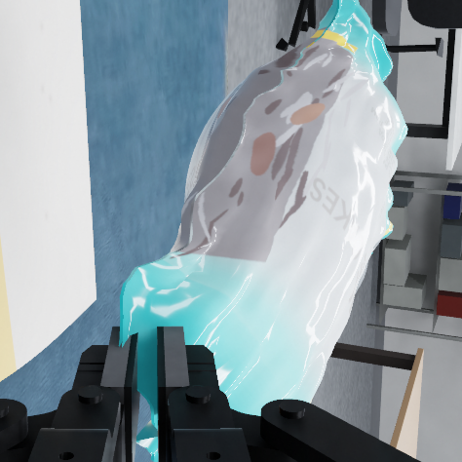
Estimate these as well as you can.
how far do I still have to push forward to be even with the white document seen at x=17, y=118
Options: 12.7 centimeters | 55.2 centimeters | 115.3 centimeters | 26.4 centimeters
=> 26.4 centimeters
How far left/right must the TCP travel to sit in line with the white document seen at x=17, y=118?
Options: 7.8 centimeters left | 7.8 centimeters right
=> 7.8 centimeters left
